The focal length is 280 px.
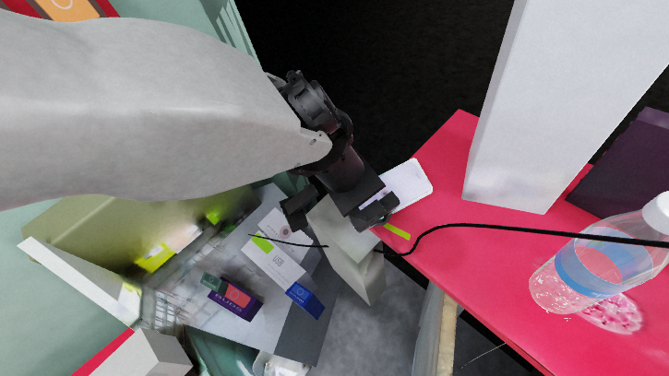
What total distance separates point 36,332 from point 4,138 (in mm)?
1273

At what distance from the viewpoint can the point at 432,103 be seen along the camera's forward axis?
214.8 centimetres

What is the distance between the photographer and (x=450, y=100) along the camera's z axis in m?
2.131

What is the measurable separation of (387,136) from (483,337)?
131.2cm

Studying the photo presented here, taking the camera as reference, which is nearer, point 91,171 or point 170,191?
point 91,171

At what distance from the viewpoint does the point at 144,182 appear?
0.171 metres

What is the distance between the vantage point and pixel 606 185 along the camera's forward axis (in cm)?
36.2

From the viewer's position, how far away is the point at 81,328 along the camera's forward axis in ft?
3.376

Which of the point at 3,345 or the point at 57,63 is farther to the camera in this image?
the point at 3,345

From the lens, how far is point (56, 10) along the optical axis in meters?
0.553

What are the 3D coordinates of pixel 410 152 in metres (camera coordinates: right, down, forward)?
(0.502, -0.238, 1.915)

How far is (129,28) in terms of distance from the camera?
0.163 metres

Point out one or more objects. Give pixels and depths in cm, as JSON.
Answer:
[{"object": "black cord", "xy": [617, 240], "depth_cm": 21.4}]

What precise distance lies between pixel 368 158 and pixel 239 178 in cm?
175.9

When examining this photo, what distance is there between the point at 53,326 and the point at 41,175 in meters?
1.257

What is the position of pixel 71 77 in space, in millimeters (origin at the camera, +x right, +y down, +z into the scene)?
(-118, -50, 125)

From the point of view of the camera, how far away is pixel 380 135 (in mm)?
2055
